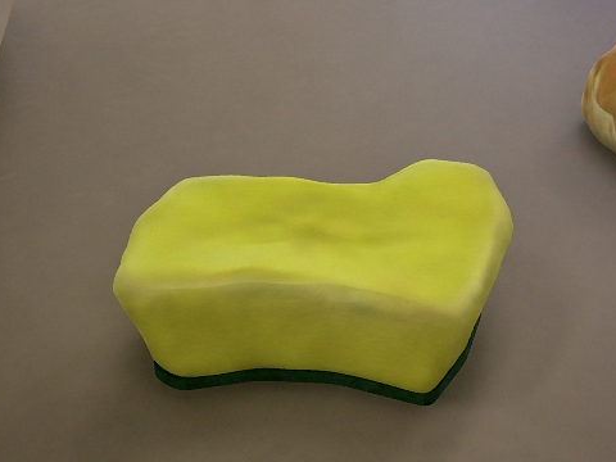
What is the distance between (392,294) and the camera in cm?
20.5

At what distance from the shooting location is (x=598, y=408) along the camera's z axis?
0.215 m

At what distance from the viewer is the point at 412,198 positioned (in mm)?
236

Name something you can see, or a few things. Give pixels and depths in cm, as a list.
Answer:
- yellow block (239,258): 21.8 cm

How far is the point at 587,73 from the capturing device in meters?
0.350

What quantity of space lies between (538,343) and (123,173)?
4.97 inches

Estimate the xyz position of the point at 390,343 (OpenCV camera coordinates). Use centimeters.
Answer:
(1.6, 2.1, 21.1)

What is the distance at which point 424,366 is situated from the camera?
211 mm

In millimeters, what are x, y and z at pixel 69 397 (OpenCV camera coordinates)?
(-48, 34, 222)

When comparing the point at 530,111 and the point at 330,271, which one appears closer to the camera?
the point at 330,271

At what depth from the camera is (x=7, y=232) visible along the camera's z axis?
10.87 inches

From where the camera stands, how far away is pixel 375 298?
20.5 cm

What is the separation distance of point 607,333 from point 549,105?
11.2cm

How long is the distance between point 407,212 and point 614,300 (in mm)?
53

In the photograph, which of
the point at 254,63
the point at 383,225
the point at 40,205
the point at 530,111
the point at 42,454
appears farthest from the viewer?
the point at 254,63

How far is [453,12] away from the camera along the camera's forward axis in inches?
15.67

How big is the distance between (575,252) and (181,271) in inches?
3.97

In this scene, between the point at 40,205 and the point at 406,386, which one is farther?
the point at 40,205
